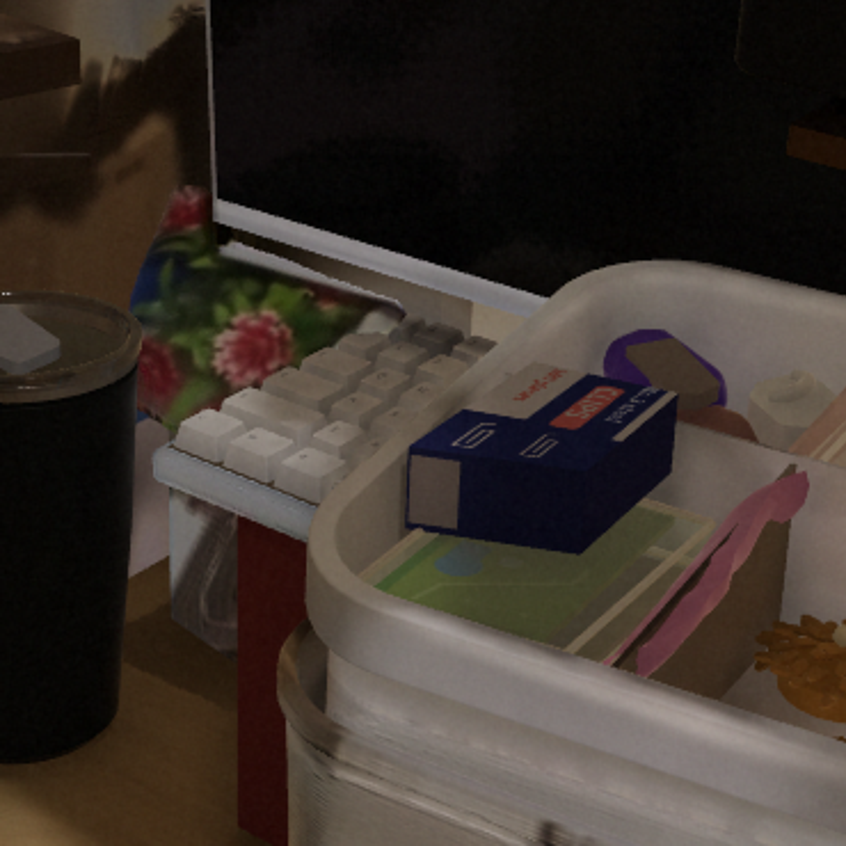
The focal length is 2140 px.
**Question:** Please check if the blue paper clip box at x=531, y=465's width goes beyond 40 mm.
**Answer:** yes

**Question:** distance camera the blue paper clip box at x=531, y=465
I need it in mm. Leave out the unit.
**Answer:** 484

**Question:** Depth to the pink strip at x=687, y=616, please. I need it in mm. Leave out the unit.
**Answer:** 454

